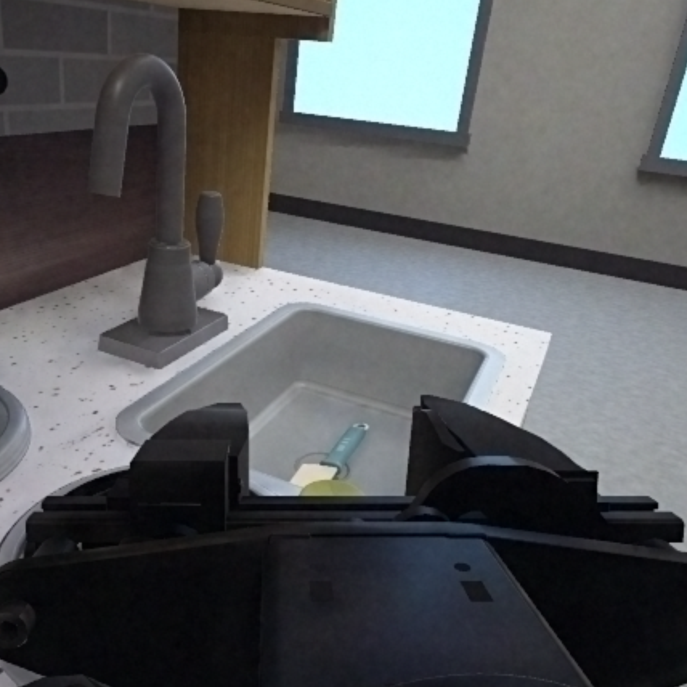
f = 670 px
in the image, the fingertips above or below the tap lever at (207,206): below
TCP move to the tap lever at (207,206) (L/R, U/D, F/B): left 6.0 cm / up 7.2 cm / forward 35.6 cm
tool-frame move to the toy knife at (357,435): right 5.1 cm / down 9.8 cm / forward 33.9 cm
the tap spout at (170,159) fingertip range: 32.7 cm
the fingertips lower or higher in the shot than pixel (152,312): lower
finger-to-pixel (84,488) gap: 17.7 cm
